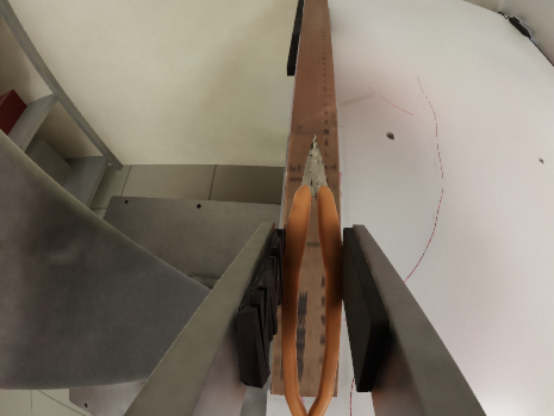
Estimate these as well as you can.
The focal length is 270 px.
* **the small orange handled scissors located at (323, 193) depth:** 91 mm
* **estimated 3D distance, the small orange handled scissors located at (323, 193) to the point at (182, 182):** 1103 mm
* **the point at (215, 269) → the point at (169, 101) length:** 631 mm
* **camera range to the point at (95, 113):** 881 mm
* **which farther the point at (169, 101) vs the point at (58, 285):** The point at (169, 101)
* **estimated depth of the point at (215, 269):** 486 mm
